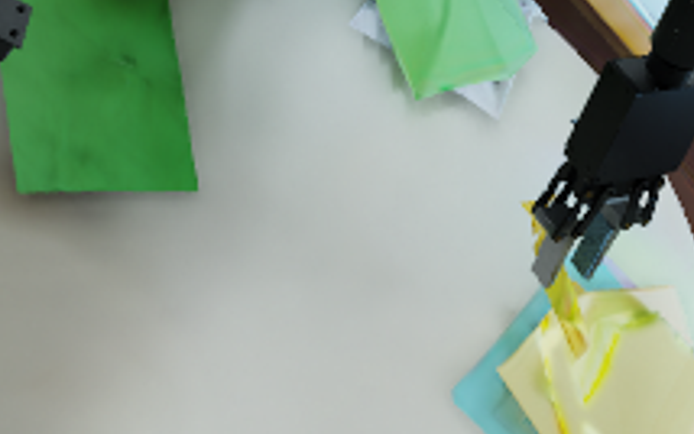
What distance separates the light blue sheet @ [510, 419] from the camera, in feet? Answer in a sentence.
Answer: It's roughly 4.7ft from the lens.
Could you estimate how far the pale yellow sheet @ [643, 403] is from the camera, in feet? Tell me briefly.
Answer: Depth: 4.9ft.
Along the viewing direction, how far away is the green sheet @ [69, 98], in feet? Tell me briefly.
Answer: Roughly 4.6ft from the viewpoint.
Tell me the distance from the camera to the point at [478, 344]. Answer in feet. Tell me briefly.
Answer: 4.8ft or so.
what depth is the point at [215, 153] at
Answer in feet. Tell me briefly.
Answer: 4.7ft, roughly.
distance the light blue sheet @ [510, 419] and the green sheet @ [69, 98]
Answer in feet. Answer in a sentence.
Answer: The distance is about 1.5ft.
Find the distance between the point at [685, 399] and the camera. Answer in feet. Tell me briefly.
Answer: Somewhere near 4.9ft.
What's the camera depth reading for the point at [400, 293], in feet? Answer in a sentence.
Answer: It's 4.7ft away.
